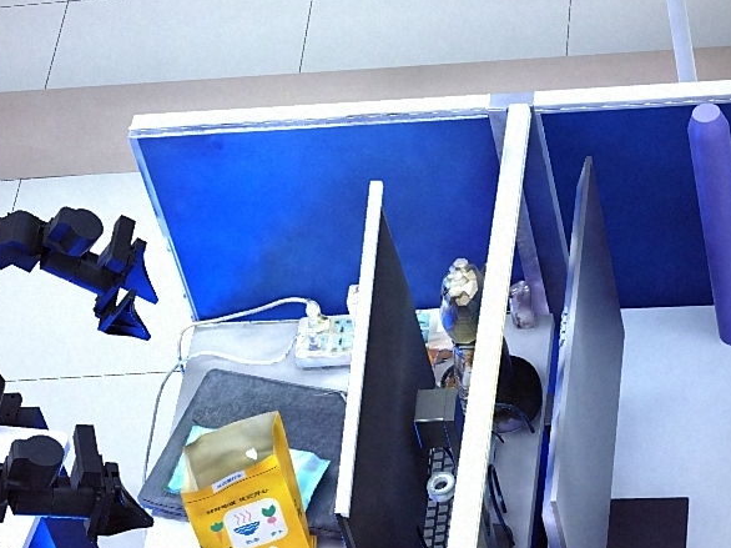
the small purplish block located at 524,300 camera depth = 4.32 metres.
viewer distance to the black monitor located at 381,451 = 3.65 metres.
camera range to pixel 629,499 = 4.07 metres.
sensor-to-pixel 198,407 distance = 4.34 metres.
